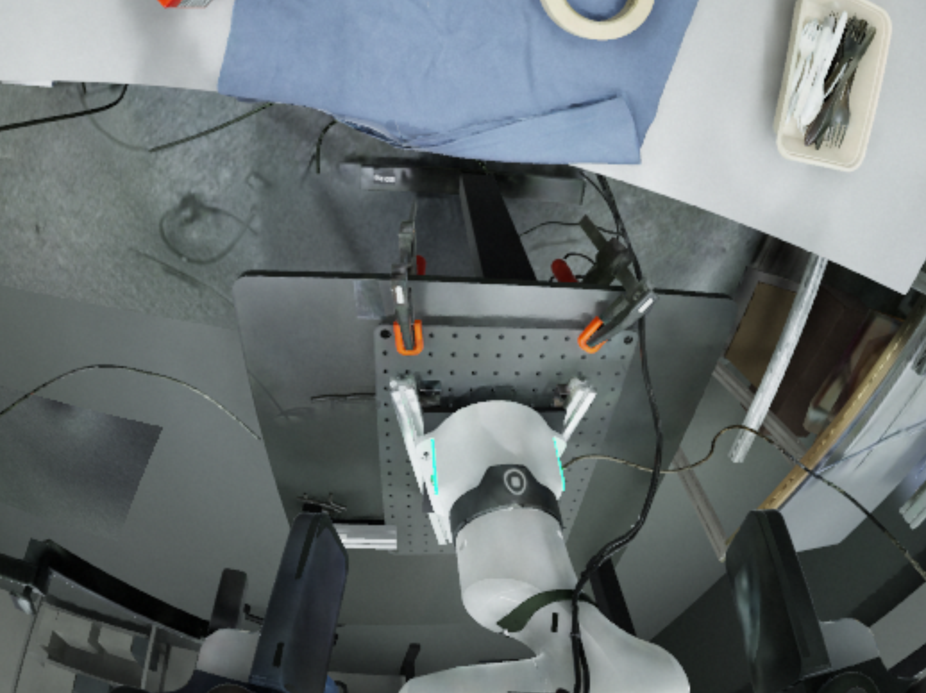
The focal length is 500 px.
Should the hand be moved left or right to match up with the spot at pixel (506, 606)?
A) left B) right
A)
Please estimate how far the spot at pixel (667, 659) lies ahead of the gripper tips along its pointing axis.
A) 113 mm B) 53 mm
B)
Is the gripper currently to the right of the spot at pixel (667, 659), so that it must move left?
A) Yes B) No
B)
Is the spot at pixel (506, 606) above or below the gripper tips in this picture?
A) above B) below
B)
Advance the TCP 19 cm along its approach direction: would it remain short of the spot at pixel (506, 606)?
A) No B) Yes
A)
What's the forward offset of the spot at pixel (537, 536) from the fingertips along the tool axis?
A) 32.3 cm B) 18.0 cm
B)
